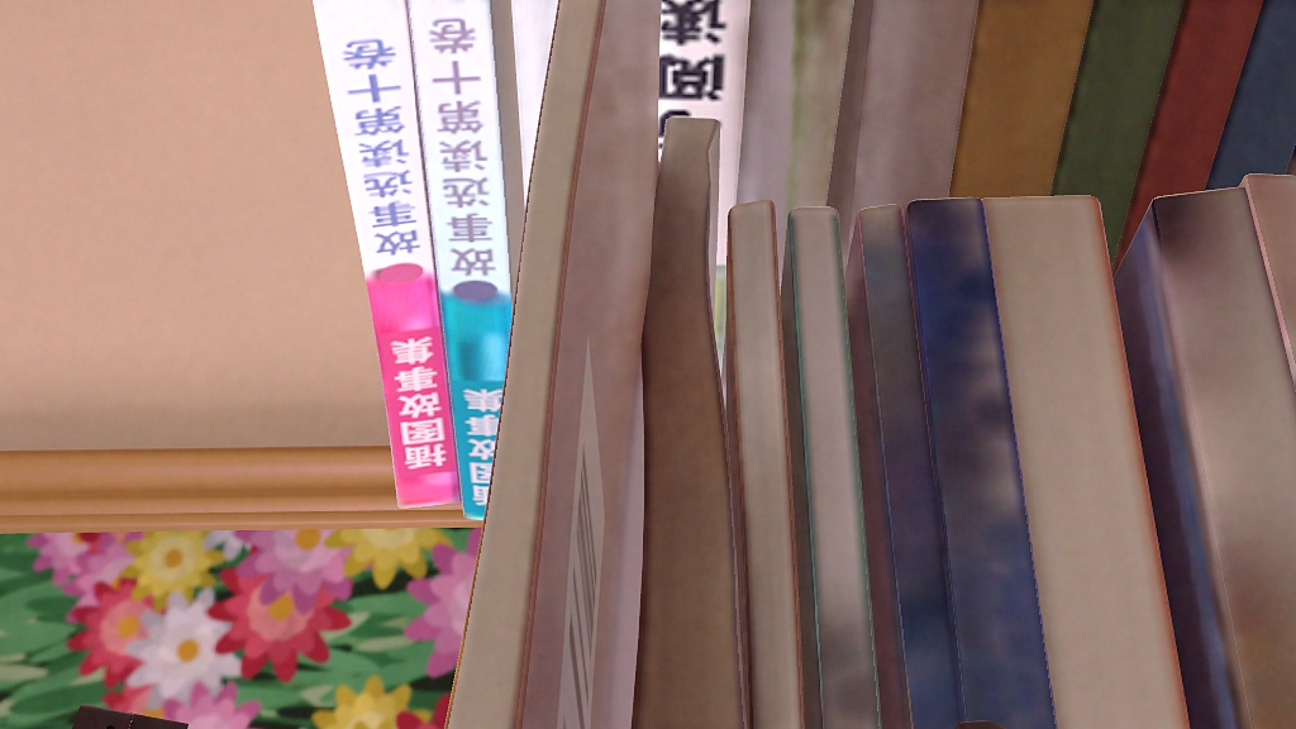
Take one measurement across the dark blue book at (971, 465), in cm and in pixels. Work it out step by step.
True size: about 1.1 cm
Endpoints: (932, 471), (1020, 459)
Size in the image = sqrt((1020 - 932)^2 + (471 - 459)^2) = 89 px
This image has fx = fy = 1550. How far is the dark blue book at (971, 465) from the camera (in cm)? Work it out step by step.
Distance = focal length * true size / size in the image = 1550 * 1.1 / 89 = 19.2 cm
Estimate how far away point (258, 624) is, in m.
0.925
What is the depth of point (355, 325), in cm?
103.8
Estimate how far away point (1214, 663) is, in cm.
18.0
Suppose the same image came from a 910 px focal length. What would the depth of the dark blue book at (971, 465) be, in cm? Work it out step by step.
Distance = focal length * true size / size in the image = 910 * 1.1 / 89 = 11.2 cm
